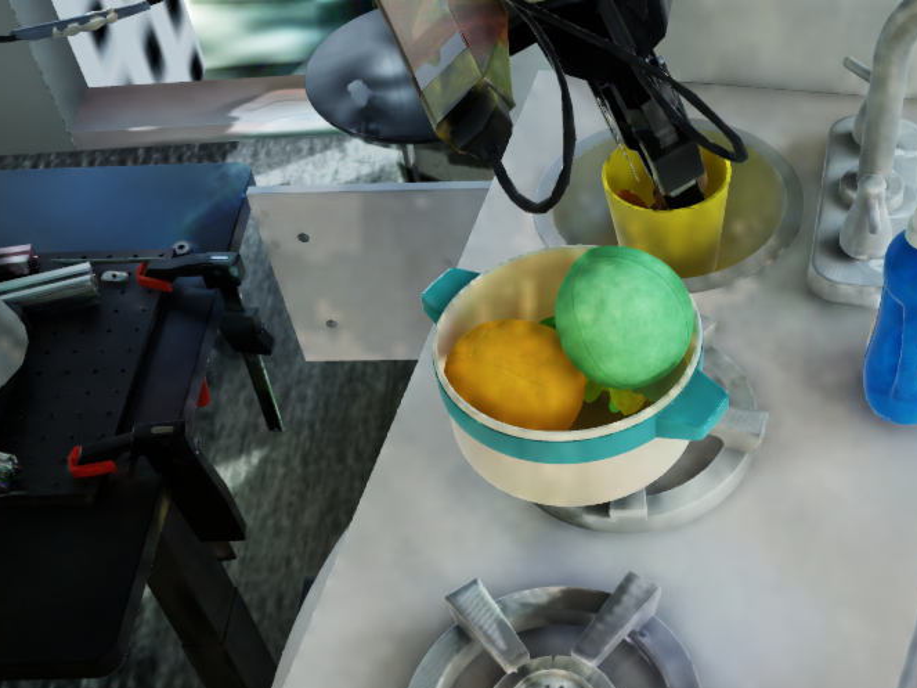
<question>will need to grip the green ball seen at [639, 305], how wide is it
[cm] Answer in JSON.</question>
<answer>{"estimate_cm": 6.1}</answer>
